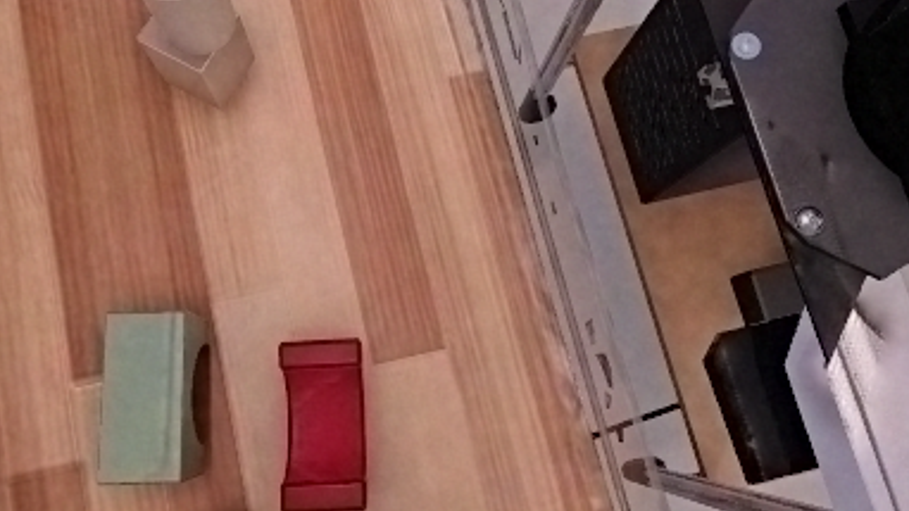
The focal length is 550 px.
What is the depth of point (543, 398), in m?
0.22
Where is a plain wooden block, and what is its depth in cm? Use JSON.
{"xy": [189, 72], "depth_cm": 21.5}
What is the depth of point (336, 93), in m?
0.24
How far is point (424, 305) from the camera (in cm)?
22.6
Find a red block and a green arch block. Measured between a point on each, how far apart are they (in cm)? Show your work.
Red block: at (322, 464), depth ≈ 19.9 cm
Green arch block: at (155, 402), depth ≈ 19.0 cm
Difference across the image ≈ 6.2 cm
Depth difference = 19.9 - 19.0 = 0.9 cm
Distance = √(difference across the image² + depth difference²) = √(6.2² + 0.9²) = 6.3 cm
